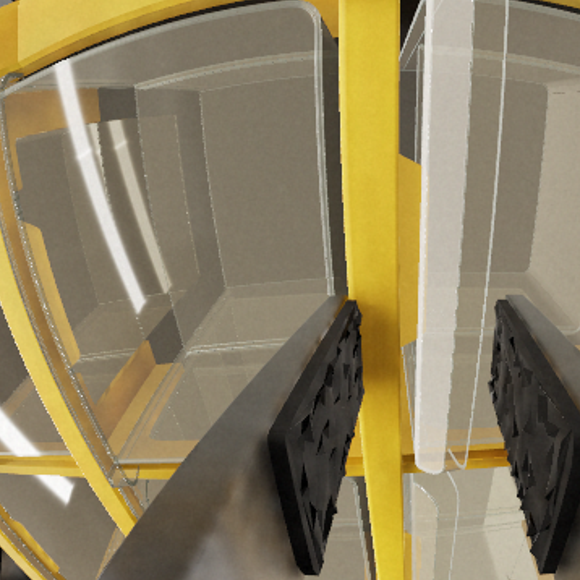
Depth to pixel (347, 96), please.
3 in
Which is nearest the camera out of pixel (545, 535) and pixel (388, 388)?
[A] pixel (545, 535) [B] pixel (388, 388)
A
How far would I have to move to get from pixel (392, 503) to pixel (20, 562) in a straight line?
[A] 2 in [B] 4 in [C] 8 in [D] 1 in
C
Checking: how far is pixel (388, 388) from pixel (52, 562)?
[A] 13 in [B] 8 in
B
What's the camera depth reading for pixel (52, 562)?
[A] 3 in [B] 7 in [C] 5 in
B
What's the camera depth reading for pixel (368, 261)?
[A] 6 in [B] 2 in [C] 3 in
C
